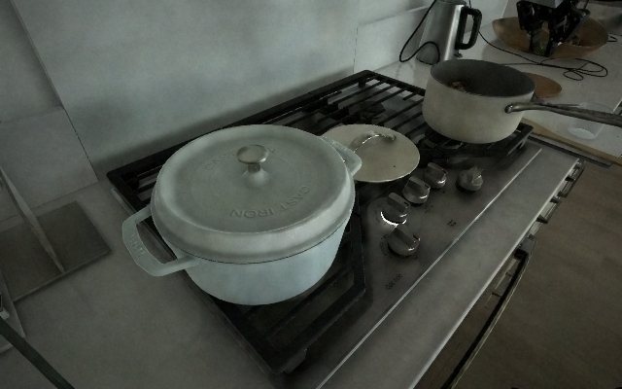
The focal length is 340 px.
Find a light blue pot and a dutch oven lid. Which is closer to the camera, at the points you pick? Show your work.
Light blue pot: at (216, 275), depth ≈ 35.8 cm
Dutch oven lid: at (299, 187), depth ≈ 40.6 cm
Compare the depths: 35.8 < 40.6
Closer: light blue pot
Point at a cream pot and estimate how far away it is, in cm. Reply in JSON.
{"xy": [455, 108], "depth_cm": 66.0}
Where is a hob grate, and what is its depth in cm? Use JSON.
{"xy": [336, 87], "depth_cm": 92.5}
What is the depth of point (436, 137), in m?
0.784
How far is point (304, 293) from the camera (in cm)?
50.6
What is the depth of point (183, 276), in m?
0.500
